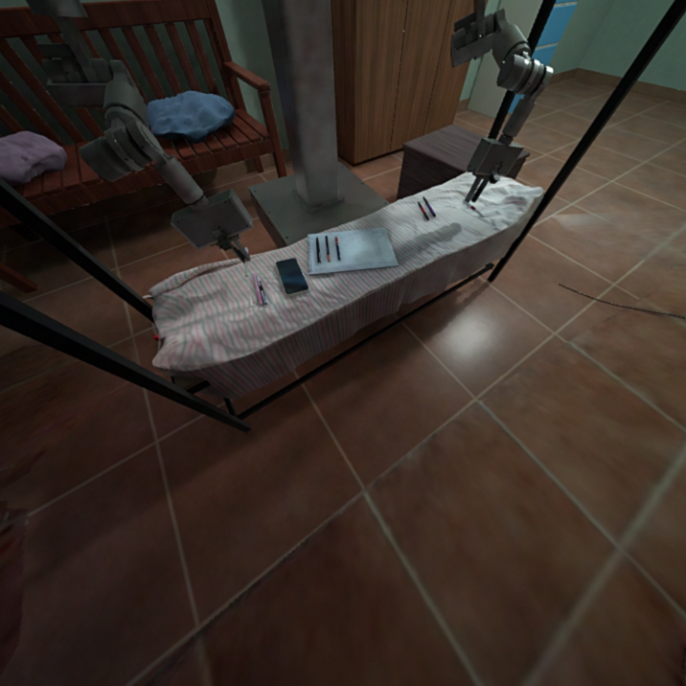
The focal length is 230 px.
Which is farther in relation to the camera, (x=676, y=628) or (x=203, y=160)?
(x=203, y=160)

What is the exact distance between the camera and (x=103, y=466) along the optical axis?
37.29 inches

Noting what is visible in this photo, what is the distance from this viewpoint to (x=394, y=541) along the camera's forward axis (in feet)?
2.593

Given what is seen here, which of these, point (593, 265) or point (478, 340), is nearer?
point (478, 340)

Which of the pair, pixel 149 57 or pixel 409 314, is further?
pixel 149 57

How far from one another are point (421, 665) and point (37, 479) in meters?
1.445

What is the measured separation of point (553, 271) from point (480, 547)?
1.518 metres

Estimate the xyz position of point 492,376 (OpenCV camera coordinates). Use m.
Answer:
(0.708, 0.143, 1.053)

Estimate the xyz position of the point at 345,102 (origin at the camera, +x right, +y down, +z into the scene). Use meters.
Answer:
(0.037, -1.872, 1.732)

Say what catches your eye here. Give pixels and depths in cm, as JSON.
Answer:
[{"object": "black phone", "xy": [286, 269], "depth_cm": 77.3}, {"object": "spiral notebook", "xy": [370, 245], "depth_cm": 82.7}, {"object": "striped sheet", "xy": [209, 317], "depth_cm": 69.2}]

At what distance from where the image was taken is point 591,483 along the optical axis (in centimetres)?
83.8

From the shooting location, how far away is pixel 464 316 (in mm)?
1219

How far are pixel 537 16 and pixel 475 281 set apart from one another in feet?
3.149

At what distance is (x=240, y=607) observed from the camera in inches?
29.04

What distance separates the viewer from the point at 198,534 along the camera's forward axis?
32.65 inches

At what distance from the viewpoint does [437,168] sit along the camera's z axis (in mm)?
1294

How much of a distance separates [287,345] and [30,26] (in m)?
2.056

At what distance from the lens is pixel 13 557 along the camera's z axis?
827 mm
